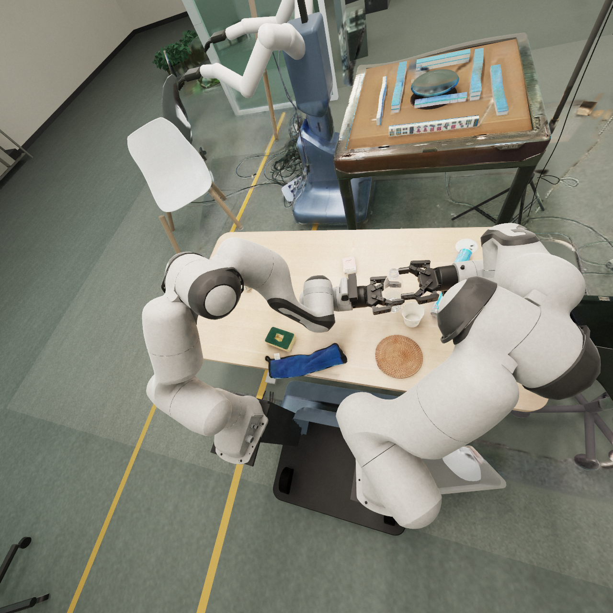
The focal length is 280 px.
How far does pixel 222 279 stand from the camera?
21.74 inches

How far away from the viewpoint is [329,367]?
3.344 ft

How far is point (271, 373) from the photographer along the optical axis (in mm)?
1046

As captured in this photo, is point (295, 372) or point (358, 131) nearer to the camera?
point (295, 372)

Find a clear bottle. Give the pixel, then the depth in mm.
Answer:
(390, 283), 848 mm

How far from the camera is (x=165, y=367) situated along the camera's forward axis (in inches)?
23.93

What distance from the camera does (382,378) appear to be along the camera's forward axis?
0.957m

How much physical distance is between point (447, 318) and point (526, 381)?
138 mm

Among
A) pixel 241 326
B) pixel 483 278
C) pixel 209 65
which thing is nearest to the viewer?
pixel 483 278

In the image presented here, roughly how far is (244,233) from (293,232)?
0.281m

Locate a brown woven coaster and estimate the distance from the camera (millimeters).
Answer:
(405, 355), 967 millimeters

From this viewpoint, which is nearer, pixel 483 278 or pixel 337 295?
pixel 483 278

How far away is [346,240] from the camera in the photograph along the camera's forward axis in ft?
4.186

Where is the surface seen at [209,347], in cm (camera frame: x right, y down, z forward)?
(-42.0, 17.8, 120.3)

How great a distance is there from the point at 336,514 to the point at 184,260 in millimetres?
1401

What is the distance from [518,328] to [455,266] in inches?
19.23

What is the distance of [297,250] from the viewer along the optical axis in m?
1.326

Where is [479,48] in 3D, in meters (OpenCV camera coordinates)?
(1.016, -1.516, 1.639)

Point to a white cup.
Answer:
(414,312)

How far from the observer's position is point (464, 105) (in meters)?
1.442
